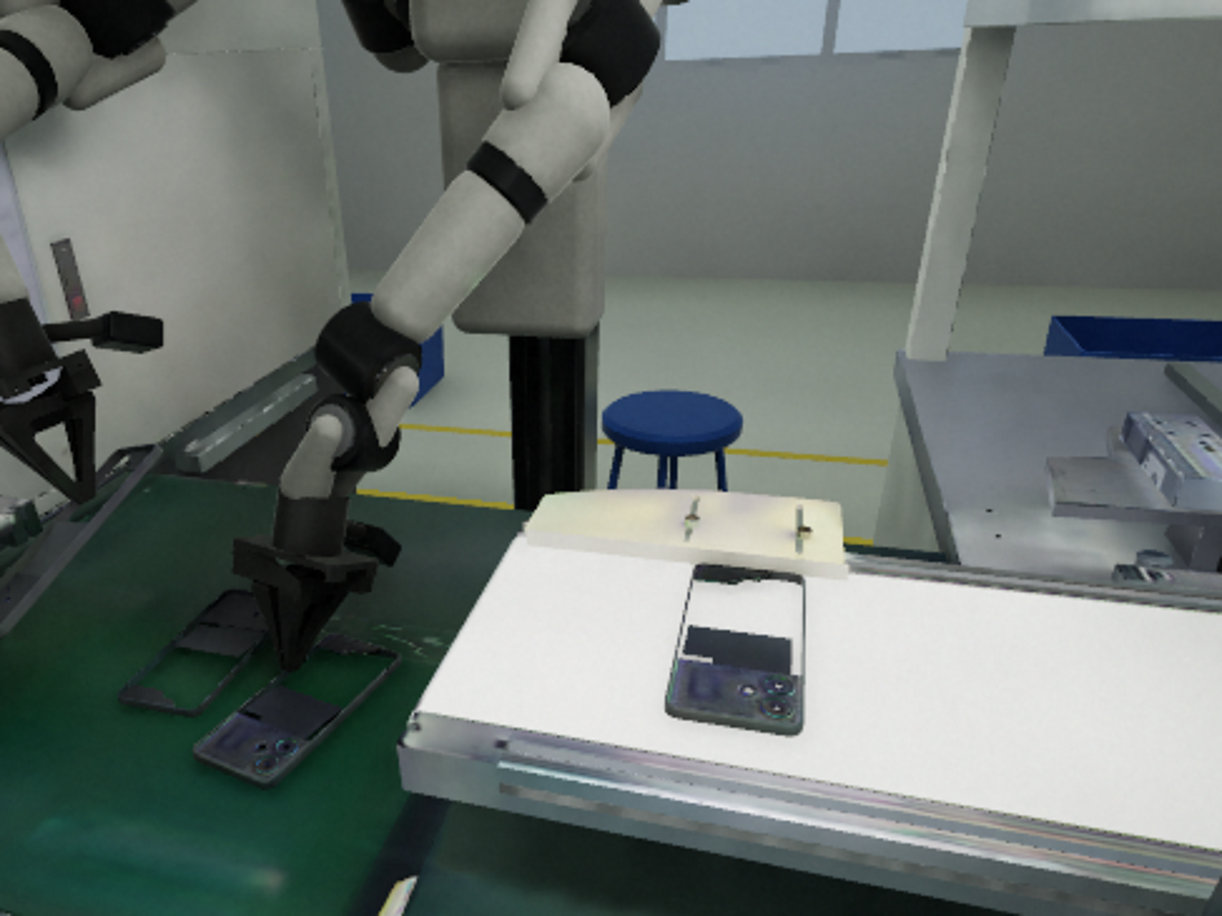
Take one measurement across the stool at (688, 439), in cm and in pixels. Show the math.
Physical size ≈ 27.3 cm
Edges: (607, 438), (735, 441)
Size in pixels = sqrt((735 - 607)^2 + (441 - 438)^2) = 128 px
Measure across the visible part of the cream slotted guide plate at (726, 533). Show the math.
Physical size ≈ 23.0 cm
Edges: (537, 507), (842, 541)
Size in pixels = sqrt((842 - 537)^2 + (541 - 507)^2) = 307 px
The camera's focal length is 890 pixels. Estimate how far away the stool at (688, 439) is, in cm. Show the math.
Distance = focal length * physical size / size in pixels = 890 * 27.3 / 128 = 189.8 cm
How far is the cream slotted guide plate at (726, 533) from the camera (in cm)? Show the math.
Distance = focal length * physical size / size in pixels = 890 * 23.0 / 307 = 66.7 cm
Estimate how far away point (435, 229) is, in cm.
63.8
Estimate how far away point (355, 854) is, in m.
0.565
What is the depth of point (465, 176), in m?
0.637
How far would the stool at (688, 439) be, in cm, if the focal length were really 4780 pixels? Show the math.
Distance = focal length * physical size / size in pixels = 4780 * 27.3 / 128 = 1019.5 cm
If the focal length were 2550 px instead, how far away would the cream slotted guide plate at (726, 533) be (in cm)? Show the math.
Distance = focal length * physical size / size in pixels = 2550 * 23.0 / 307 = 191.0 cm
